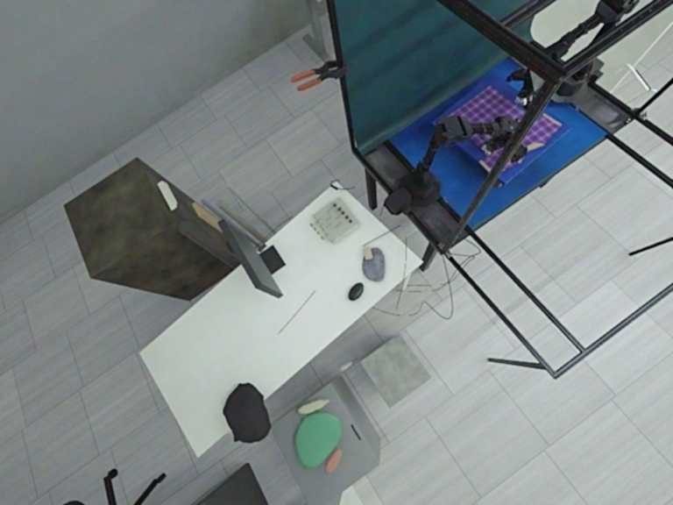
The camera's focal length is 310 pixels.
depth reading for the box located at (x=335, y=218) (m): 1.59
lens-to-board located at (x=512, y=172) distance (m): 1.43
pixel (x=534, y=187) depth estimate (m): 1.49
